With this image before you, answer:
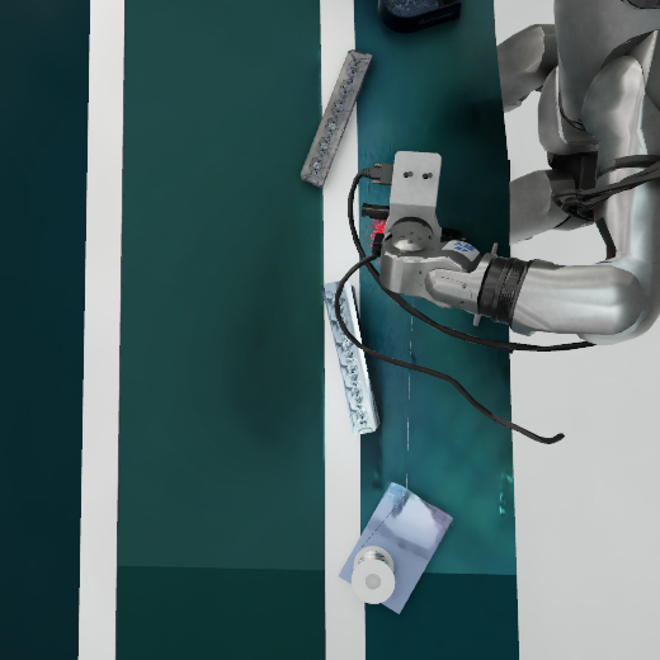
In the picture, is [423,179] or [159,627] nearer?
[423,179]

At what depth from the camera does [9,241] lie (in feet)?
2.78

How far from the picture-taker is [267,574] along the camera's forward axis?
784 mm

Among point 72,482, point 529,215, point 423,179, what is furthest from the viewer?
point 529,215

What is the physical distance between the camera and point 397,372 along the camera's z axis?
0.78m

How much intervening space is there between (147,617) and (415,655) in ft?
1.24

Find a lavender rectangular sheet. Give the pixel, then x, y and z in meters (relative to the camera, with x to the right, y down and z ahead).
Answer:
[416, 517], at (0.119, 0.256, 0.767)

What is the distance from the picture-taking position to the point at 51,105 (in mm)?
856

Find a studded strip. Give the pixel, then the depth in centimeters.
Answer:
[329, 138], 80.1 centimeters

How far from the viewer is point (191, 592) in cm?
79.2

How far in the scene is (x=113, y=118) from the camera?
84.5cm

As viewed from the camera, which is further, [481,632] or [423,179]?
[481,632]

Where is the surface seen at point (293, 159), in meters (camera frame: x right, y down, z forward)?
(-0.053, -0.249, 0.818)

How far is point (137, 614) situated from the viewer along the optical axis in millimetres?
796

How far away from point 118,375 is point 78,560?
0.891ft

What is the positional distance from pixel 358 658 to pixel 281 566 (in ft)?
0.52

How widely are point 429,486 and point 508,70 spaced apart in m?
0.67

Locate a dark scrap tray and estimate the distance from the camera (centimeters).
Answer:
(408,0), 81.4 centimeters

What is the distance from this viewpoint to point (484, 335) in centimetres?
77.7

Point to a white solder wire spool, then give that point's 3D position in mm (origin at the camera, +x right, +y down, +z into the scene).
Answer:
[369,581], at (51, 322, 716)

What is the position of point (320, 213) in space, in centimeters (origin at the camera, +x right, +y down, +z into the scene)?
(-1.4, -16.8, 80.9)
